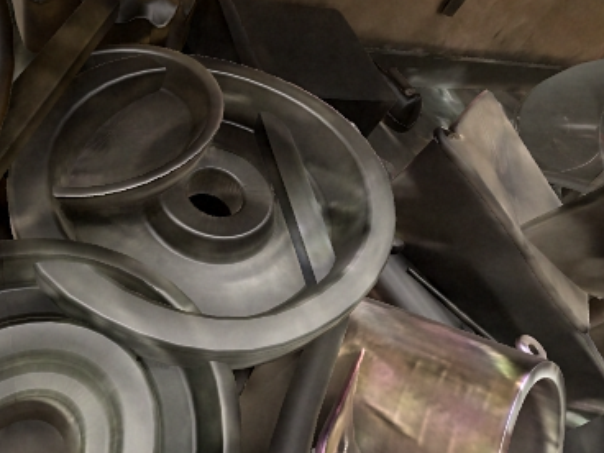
[request] How much further from the camera does the point at column 585, row 248 appear to be than the curved metal component near column 168, row 145? Use cm.
[reply] ~11.5 centimetres
[request] Tell me the distance from the viewpoint to the point at column 327, row 445. Use cm.
[reply] ~14.3 centimetres
[request] closest to cam between the point at column 494, row 135 and the point at column 311, row 435?
[reply] the point at column 311, row 435
